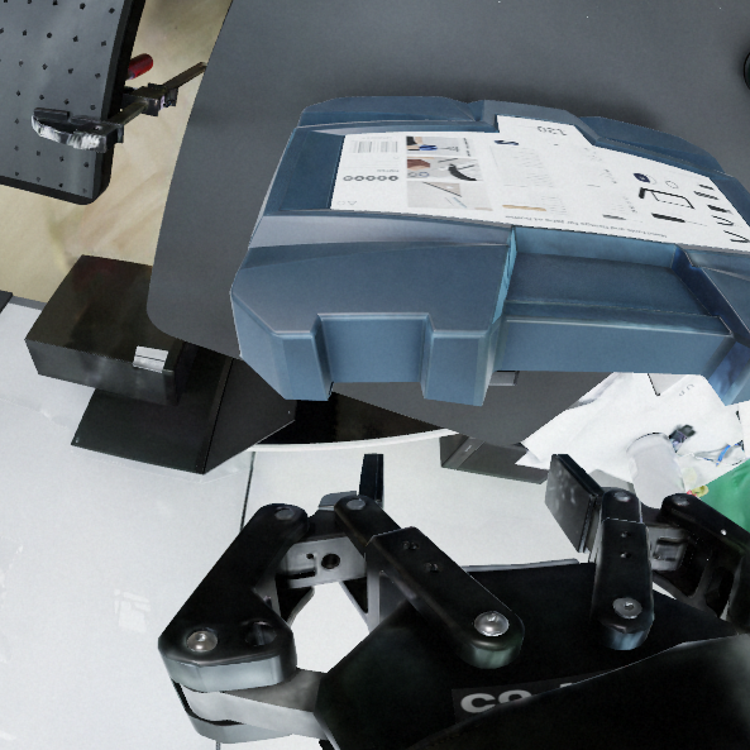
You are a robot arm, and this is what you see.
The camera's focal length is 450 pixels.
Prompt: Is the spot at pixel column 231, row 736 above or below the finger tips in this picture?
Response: Below

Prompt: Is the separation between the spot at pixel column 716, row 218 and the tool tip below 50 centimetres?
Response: Yes

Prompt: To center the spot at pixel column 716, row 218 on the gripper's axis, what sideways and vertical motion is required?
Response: Right by 19.6 centimetres / up by 12.9 centimetres

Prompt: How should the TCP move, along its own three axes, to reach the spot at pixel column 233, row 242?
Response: Left by 21.5 centimetres / up by 12.4 centimetres / forward by 37.2 centimetres

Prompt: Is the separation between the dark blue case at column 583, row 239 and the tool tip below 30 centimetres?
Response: Yes

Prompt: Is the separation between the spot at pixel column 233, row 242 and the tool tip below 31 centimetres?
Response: No

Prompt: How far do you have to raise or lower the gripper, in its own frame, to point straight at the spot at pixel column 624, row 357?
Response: Up by 3.8 centimetres

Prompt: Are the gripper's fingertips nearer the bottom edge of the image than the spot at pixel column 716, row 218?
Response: Yes

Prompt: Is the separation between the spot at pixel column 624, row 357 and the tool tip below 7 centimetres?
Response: No

